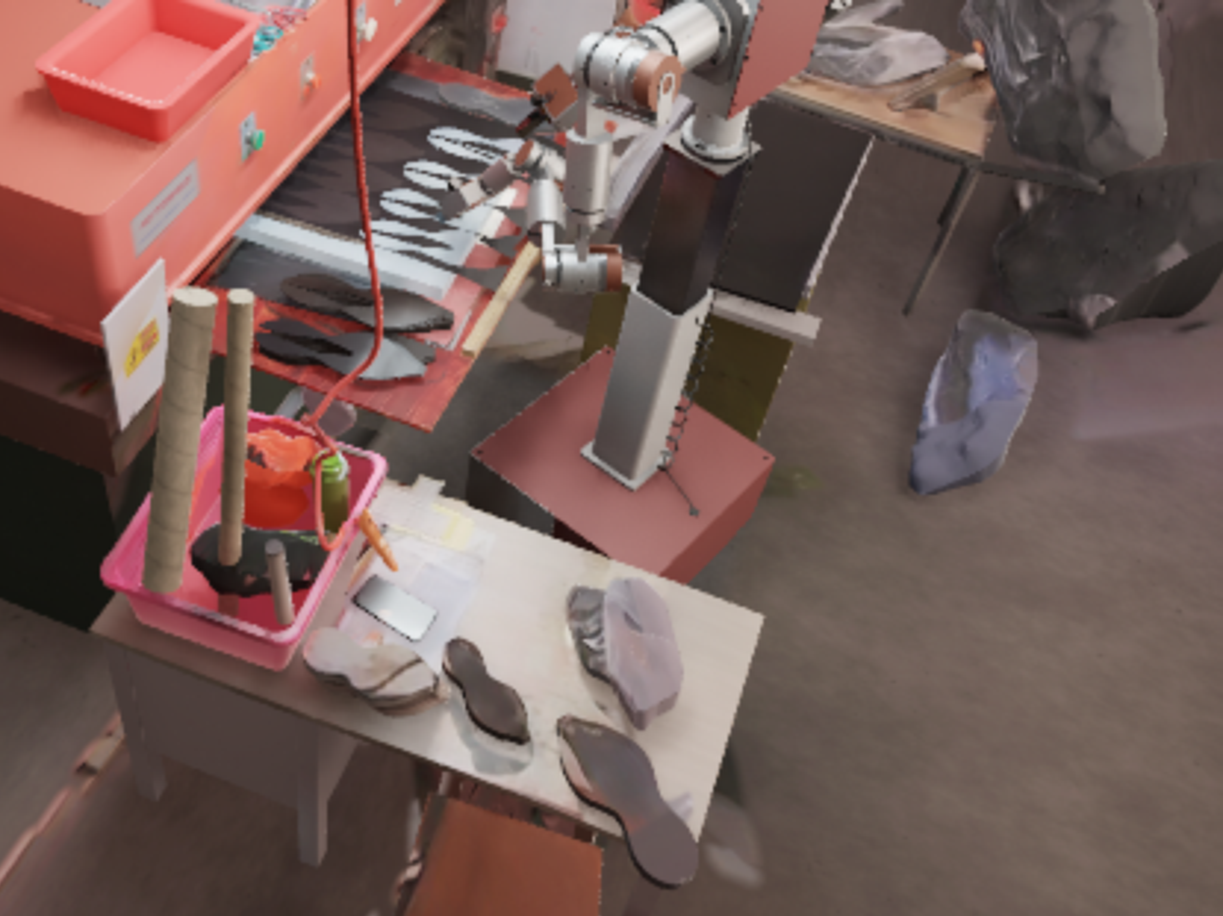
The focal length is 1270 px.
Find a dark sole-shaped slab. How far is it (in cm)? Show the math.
Pixel: (602, 752)
Edge pixels: (563, 715), (692, 874)
Span in the image = √((692 − 563)² + (874 − 715)²) = 205 px
Real span ≈ 35.8 cm
Depth = focal length × real span / span in the image = 1270 × 35.8 / 205 = 221.8 cm
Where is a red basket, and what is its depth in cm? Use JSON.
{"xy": [181, 42], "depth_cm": 249.6}
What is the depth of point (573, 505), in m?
3.145
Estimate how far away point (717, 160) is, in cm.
250.5
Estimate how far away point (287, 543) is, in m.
2.301
